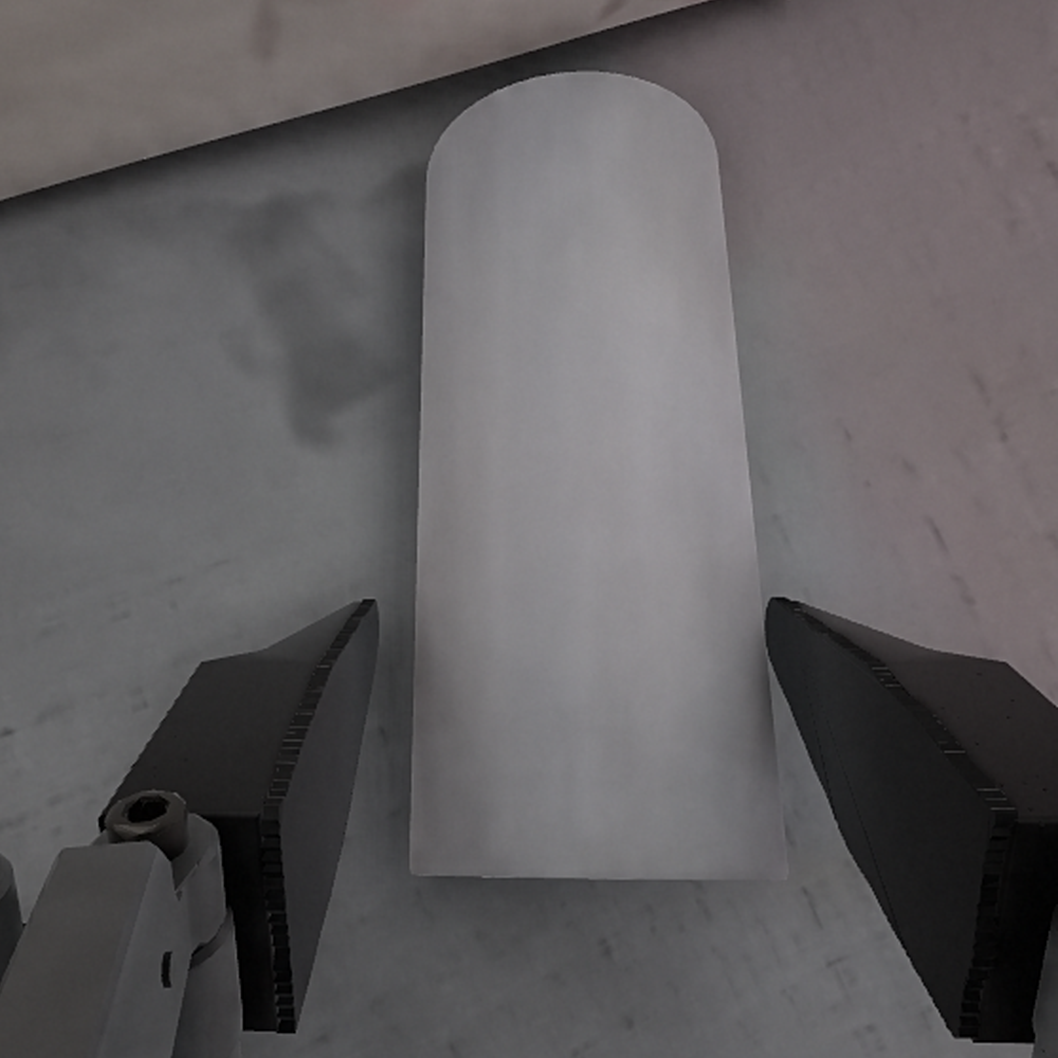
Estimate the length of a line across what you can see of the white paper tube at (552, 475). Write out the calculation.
True size ≈ 4.1 cm
Opposite edges: (419, 475), (748, 475)
Size in the image = 748 − 419 = 329 px
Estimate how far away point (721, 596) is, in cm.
10.9
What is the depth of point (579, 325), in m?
0.12
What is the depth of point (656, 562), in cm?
10.6
